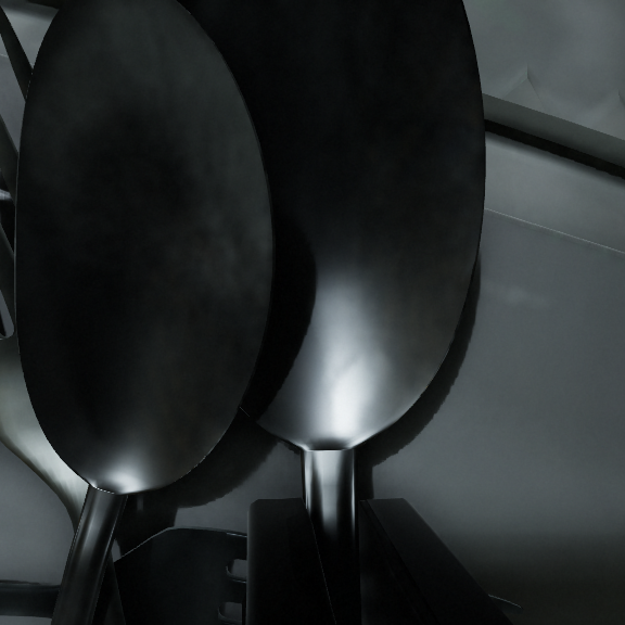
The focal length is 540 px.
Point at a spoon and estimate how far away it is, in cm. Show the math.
Pixel: (164, 212)
Opposite edges: (15, 312), (271, 312)
Span in pixels = 271 − 15 = 256 px
Actual span ≈ 3.4 cm
Distance from the camera = focal length × actual span / span in pixels = 540 × 3.4 / 256 = 7.2 cm
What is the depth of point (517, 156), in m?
0.12
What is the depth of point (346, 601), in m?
0.07
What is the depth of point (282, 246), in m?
0.08
